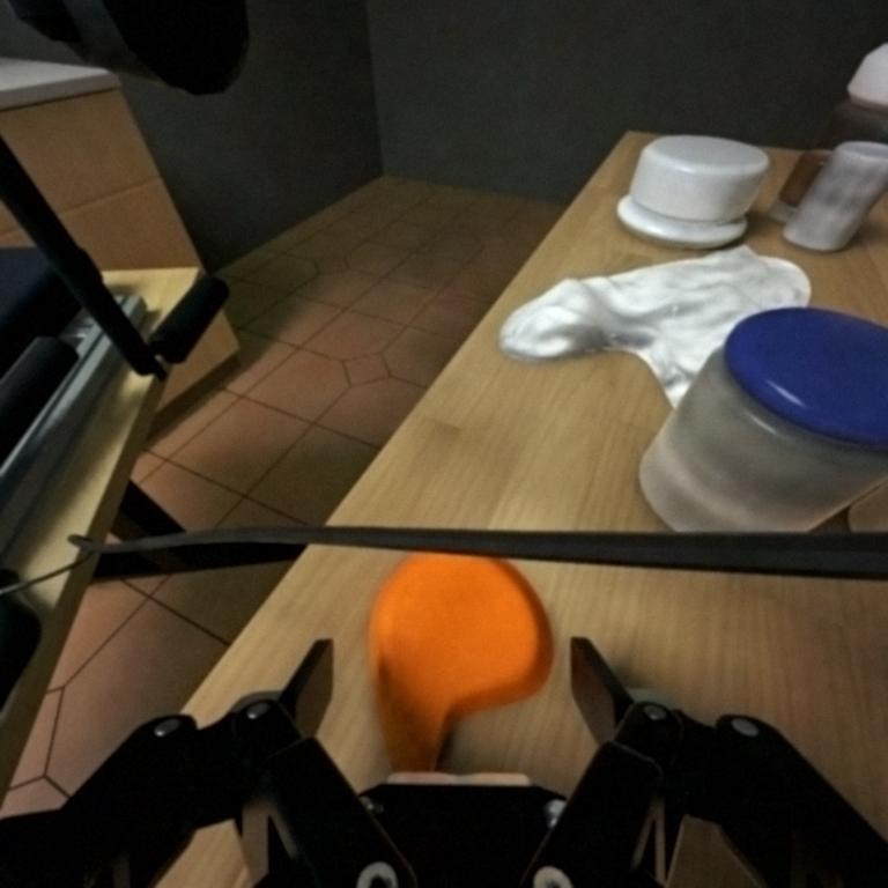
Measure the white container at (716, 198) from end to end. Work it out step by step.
Actual size ≈ 13.5 cm
Edges: (669, 246), (714, 137)
Size in pixels = √((714 − 669)² + (246 − 137)²) = 118 px
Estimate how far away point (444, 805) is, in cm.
7.5
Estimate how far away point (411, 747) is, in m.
0.144
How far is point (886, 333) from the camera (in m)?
0.157
